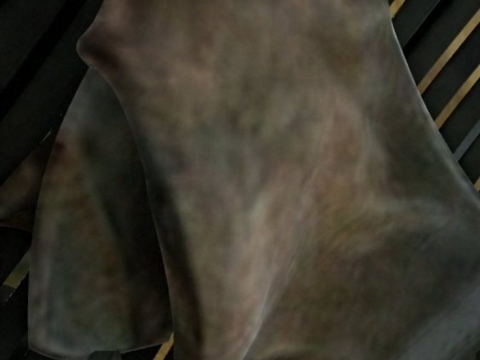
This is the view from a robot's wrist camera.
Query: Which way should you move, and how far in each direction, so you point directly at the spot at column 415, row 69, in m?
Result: 0.087 right and 0.058 up
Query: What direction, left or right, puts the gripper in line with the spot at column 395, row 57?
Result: right
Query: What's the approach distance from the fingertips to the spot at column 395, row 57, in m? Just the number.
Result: 0.160
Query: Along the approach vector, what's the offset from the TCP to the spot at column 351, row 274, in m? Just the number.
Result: 0.147
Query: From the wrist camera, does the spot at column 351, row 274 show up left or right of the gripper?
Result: right
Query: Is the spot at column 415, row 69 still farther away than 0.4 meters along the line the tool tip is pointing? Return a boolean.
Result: false
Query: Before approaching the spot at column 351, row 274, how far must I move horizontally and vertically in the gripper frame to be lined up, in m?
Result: 0.045 right and 0.066 down
